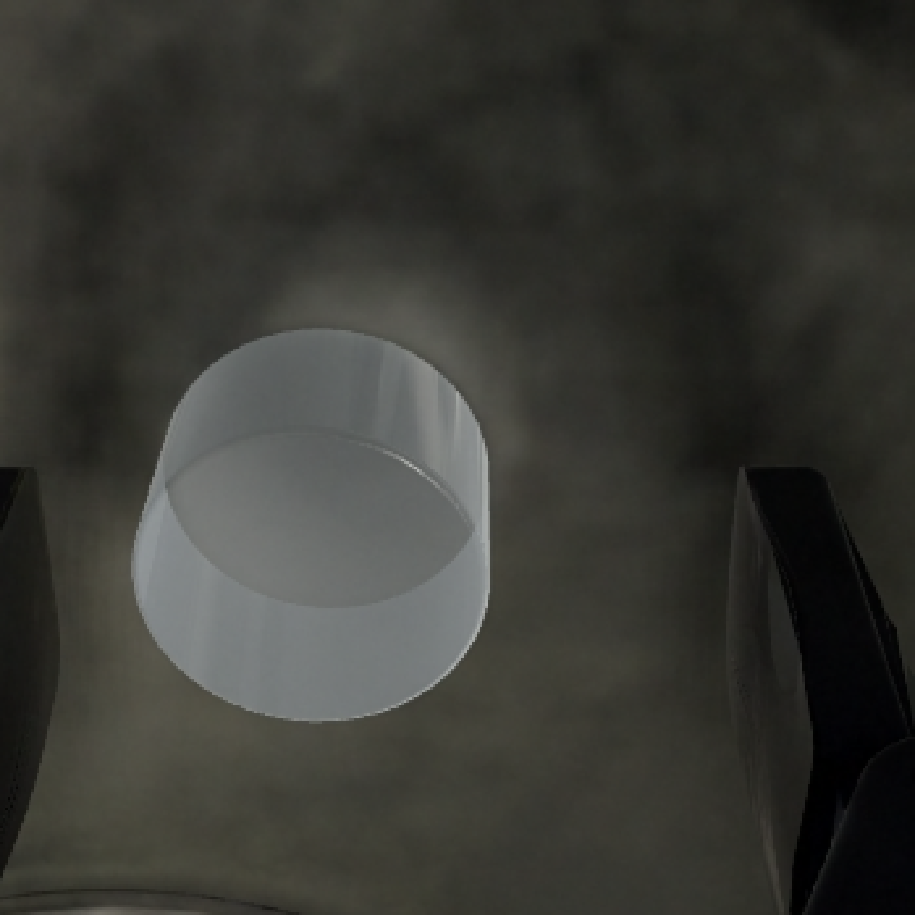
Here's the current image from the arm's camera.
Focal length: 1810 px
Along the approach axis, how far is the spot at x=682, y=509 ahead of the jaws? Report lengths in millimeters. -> roughly 7 millimeters
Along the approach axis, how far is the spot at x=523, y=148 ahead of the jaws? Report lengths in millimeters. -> roughly 7 millimeters
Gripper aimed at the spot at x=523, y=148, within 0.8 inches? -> nope
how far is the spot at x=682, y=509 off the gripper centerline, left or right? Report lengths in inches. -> right by 1.0 inches
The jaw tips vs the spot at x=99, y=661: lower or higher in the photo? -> higher
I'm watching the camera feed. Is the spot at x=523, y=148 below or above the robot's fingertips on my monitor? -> above
